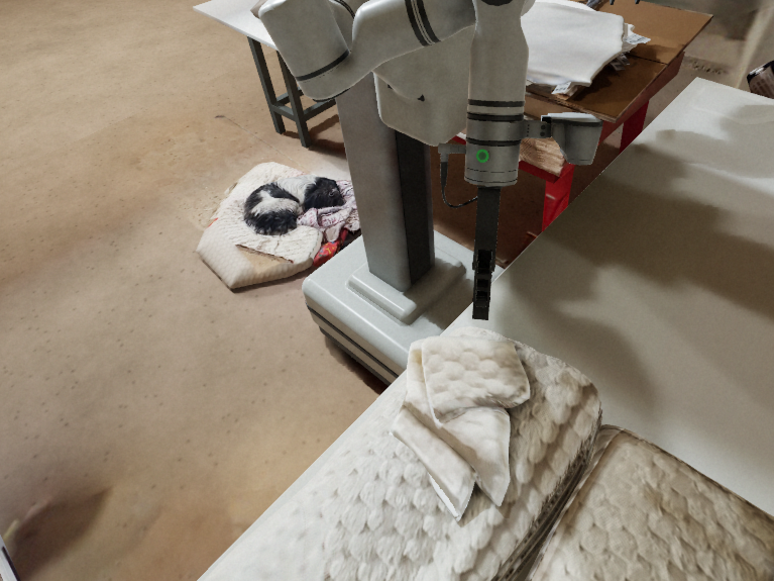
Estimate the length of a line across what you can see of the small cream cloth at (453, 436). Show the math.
Real size ≈ 18.5 cm
Edges: (439, 499), (477, 338)
Size in the image = sqrt((477 - 439)^2 + (499 - 338)^2) = 165 px
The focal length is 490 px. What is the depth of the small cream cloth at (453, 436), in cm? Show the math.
Depth = focal length * real size / size in the image = 490 * 18.5 / 165 = 54.9 cm
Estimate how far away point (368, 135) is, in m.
1.139
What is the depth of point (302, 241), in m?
2.048
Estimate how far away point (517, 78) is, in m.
0.463
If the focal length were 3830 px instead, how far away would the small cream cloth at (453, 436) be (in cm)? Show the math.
Depth = focal length * real size / size in the image = 3830 * 18.5 / 165 = 429.4 cm
